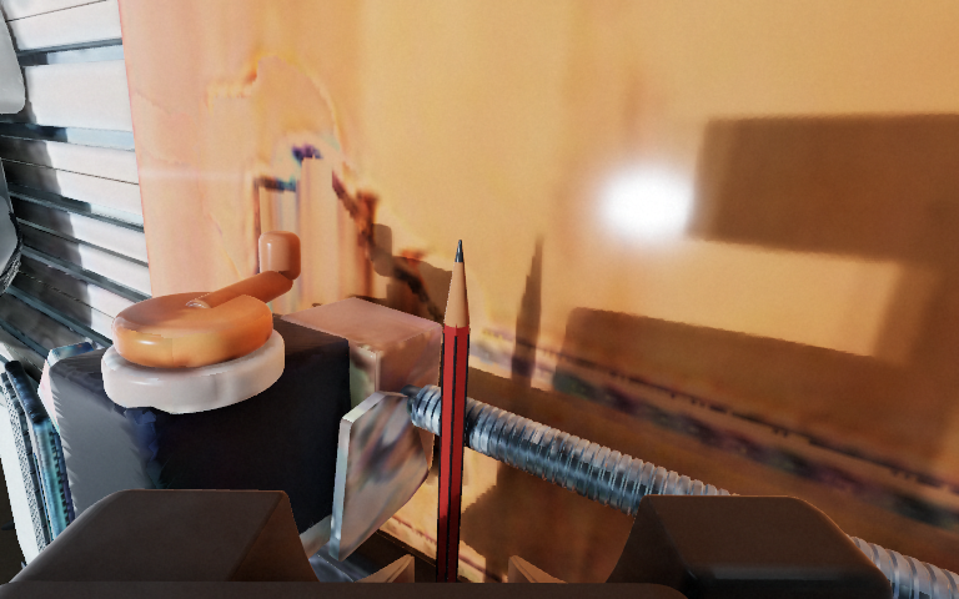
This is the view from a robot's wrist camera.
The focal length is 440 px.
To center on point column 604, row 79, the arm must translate right.
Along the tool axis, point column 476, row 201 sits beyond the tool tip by 2.8 cm.
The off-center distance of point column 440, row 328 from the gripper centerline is 0.6 cm left.
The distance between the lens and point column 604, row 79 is 10.8 cm.
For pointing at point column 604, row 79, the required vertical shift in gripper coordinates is up.
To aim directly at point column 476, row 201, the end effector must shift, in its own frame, up.
